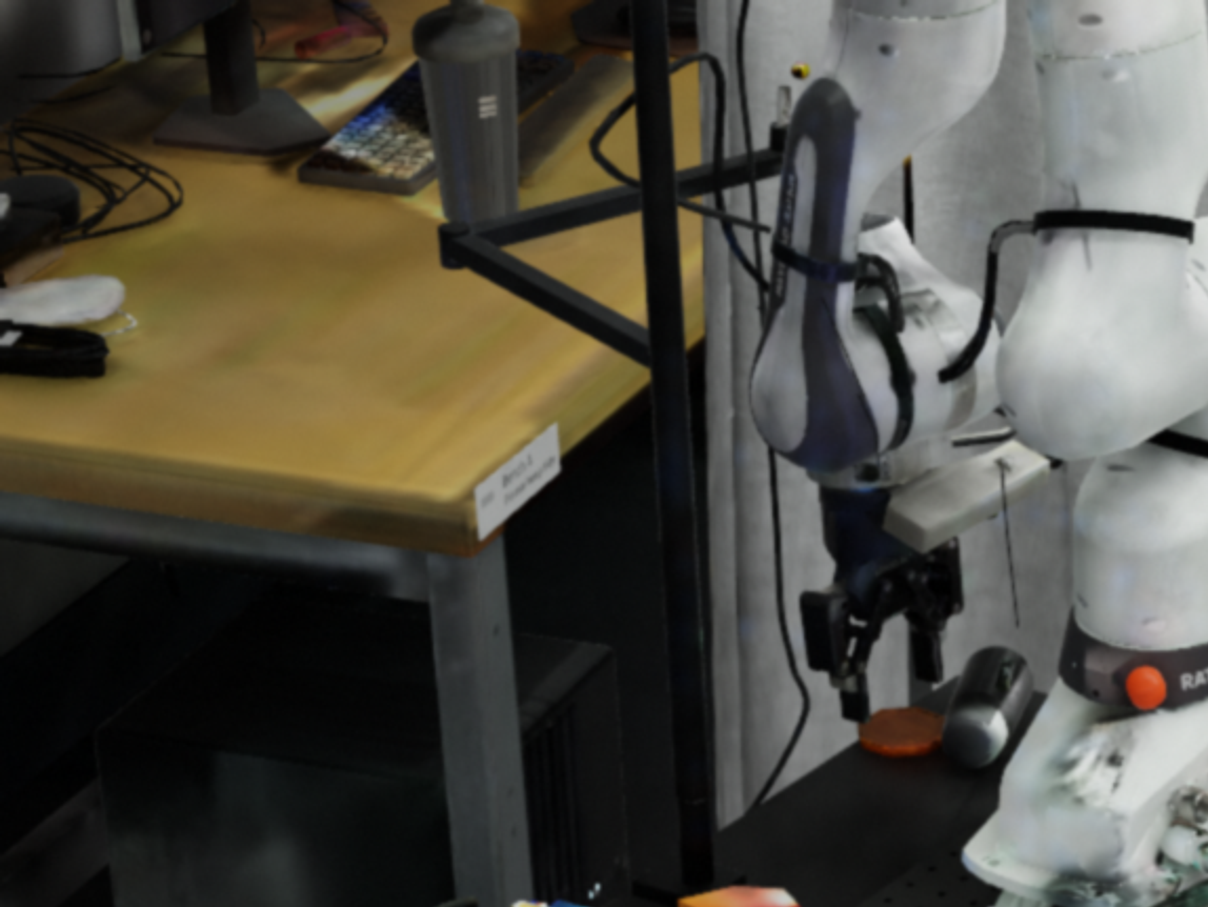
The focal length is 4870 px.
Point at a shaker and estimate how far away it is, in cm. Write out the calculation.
Position in the image: (485, 148)
Edge pixels: (427, 111), (517, 111)
Size in the image = 517 - 427 = 90 px
Real size: about 8.4 cm
Distance from the camera = focal length * real size / size in the image = 4870 * 8.4 / 90 = 454.5 cm
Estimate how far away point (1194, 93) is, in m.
2.978
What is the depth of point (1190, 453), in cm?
309.6
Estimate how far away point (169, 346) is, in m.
4.360
